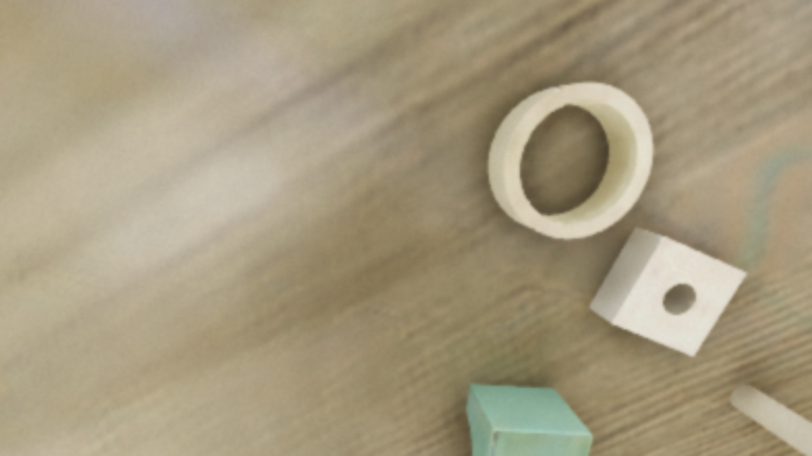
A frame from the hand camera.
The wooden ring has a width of 42 millimeters.
